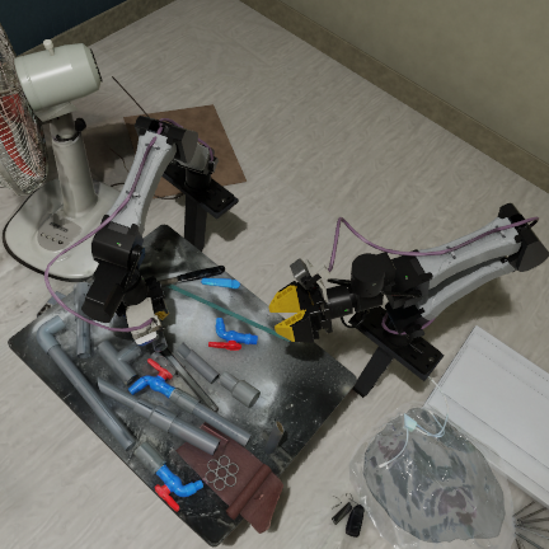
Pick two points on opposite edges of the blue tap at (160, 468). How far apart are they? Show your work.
True size ≈ 13.2 cm
Opposite edges: (138, 446), (188, 496)
Size in the image = √((188 - 138)² + (496 - 446)²) = 71 px
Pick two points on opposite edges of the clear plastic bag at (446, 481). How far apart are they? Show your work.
True size ≈ 35.9 cm
Opposite edges: (383, 537), (489, 445)
Size in the image = √((489 - 383)² + (537 - 445)²) = 140 px
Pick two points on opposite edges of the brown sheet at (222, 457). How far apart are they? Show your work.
True size ≈ 9.6 cm
Opposite edges: (202, 478), (237, 443)
Size in the image = √((237 - 202)² + (478 - 443)²) = 49 px
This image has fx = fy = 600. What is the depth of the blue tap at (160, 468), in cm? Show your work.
Distance from the camera = focal length × true size / size in the image = 600 × 13.2 / 71 = 111.5 cm
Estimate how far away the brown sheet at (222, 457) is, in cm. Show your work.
Distance from the camera = focal length × true size / size in the image = 600 × 9.6 / 49 = 117.6 cm
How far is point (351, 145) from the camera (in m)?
2.110
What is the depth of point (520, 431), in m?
1.556
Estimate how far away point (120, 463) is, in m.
1.421
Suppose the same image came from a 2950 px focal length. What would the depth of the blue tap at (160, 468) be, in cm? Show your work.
Distance from the camera = focal length × true size / size in the image = 2950 × 13.2 / 71 = 548.5 cm
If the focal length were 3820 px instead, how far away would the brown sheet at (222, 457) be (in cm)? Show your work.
Distance from the camera = focal length × true size / size in the image = 3820 × 9.6 / 49 = 748.4 cm
